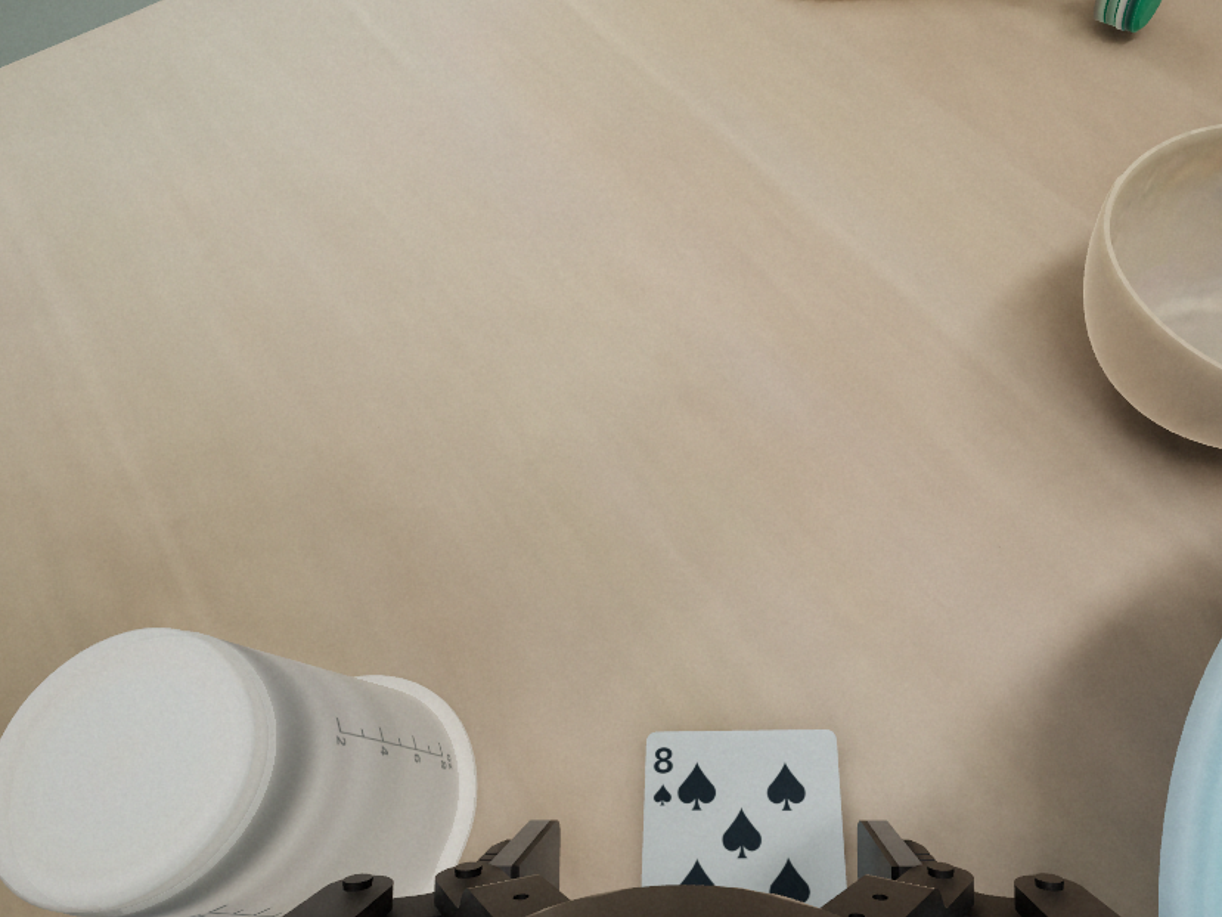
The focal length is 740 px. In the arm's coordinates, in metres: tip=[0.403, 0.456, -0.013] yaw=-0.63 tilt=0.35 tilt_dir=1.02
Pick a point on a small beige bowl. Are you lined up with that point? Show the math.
Small beige bowl: at (1200, 301)
Where the gripper would land: (713, 861)
Gap right in the image ≈ 0.186 m
Gap up in the image ≈ 0.195 m
Image right, in the arm's axes = (cos(yaw), sin(yaw)) = (cos(-0.63), sin(-0.63)) = (0.808, -0.589)
Image up, in the arm's axes = (-sin(yaw), cos(yaw)) = (0.589, 0.808)
Move = gap right · image right + gap up · image up = 0.186 · (0.808, -0.589) + 0.195 · (0.589, 0.808) = (0.265, 0.048) m
Target = tip + move = (0.403, 0.456) + (0.265, 0.048) = (0.668, 0.504) m
Length of the move = √(0.265² + 0.048²) = 0.269 m
Lined up (within 0.02 m)? 0.269 ≥ 0.02, so no
